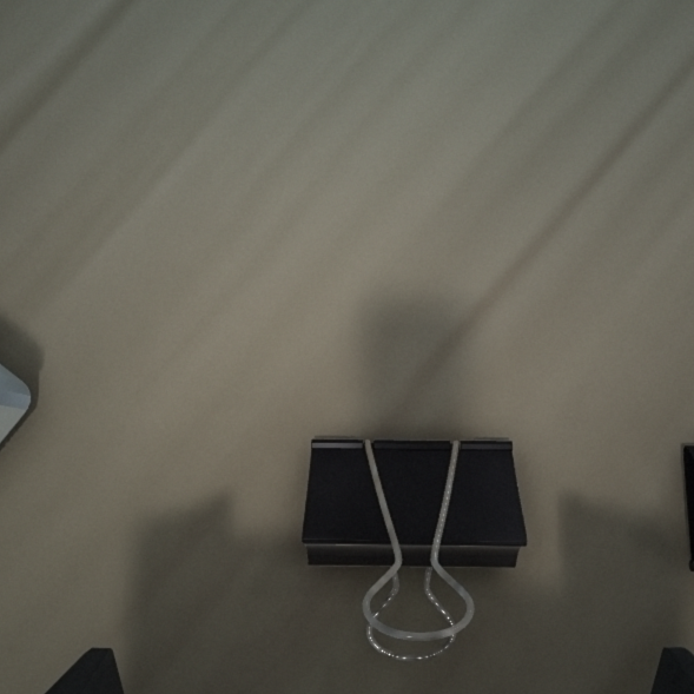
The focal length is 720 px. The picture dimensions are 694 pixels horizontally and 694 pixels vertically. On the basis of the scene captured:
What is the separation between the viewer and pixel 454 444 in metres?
0.178

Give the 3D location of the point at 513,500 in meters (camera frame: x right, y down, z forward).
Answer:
(0.039, 0.035, 0.168)

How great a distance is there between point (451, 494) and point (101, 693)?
3.51 inches

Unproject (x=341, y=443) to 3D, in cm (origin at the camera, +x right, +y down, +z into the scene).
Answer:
(-0.1, 2.4, 18.0)

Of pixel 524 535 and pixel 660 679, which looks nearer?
pixel 660 679

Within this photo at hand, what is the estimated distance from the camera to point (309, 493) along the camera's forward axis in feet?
0.563

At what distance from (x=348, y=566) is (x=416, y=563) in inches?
0.65

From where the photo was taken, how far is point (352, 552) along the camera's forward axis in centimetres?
17.2

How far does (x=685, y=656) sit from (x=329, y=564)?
92mm

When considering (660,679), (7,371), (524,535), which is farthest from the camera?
(7,371)

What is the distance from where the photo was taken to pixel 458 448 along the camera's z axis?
180 mm

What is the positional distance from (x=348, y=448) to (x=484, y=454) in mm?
34

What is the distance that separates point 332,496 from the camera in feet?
0.559

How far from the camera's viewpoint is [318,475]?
0.575 ft

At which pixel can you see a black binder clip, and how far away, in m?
(385, 497), 0.170 m

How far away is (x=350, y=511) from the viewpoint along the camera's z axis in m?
0.167

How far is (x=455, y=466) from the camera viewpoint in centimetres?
17.3
